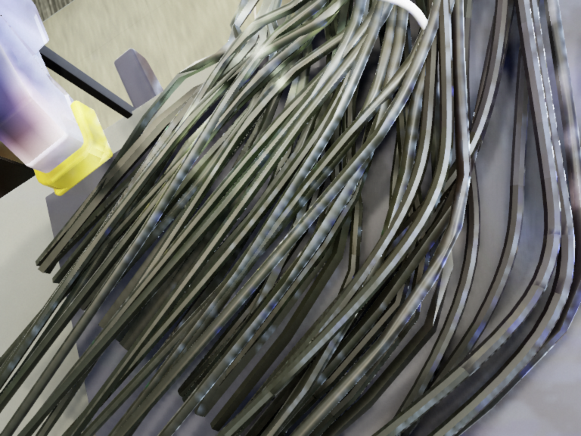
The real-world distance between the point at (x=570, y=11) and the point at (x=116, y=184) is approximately 0.179 m.
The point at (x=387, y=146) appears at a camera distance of 0.138 m.
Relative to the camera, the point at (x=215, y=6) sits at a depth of 1.430 m.
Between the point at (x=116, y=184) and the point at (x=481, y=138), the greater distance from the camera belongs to the point at (x=116, y=184).
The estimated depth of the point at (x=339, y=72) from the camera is 0.128 m.
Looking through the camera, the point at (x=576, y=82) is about 0.123 m away.
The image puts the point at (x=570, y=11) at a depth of 0.128 m.
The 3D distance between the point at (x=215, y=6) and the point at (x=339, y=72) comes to 1.516 m.
